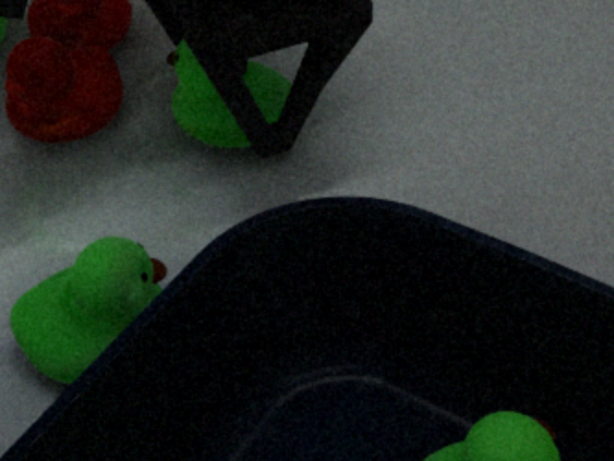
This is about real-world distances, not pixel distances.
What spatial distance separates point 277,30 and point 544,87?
16.0 centimetres

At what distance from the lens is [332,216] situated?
0.317 m

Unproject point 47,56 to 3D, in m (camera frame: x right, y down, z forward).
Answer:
(-0.104, -0.070, 0.417)

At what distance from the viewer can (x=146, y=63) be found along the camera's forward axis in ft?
1.574

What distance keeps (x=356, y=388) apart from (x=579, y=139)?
164 mm

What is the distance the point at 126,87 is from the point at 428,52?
14.1cm

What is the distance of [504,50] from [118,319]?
9.37 inches

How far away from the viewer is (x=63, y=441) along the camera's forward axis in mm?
268

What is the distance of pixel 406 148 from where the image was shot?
0.436 m

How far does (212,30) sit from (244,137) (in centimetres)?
8.6

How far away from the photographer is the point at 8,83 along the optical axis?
0.420m

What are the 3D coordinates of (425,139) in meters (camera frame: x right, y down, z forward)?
(0.050, -0.039, 0.440)

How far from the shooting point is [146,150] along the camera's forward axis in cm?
43.7

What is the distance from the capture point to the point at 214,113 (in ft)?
1.393

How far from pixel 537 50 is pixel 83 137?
0.213 m

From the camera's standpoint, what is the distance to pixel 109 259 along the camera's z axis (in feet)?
1.101

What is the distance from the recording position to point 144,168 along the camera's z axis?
42.9 cm

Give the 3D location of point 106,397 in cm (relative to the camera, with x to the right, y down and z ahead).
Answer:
(-5.3, 4.4, 27.8)
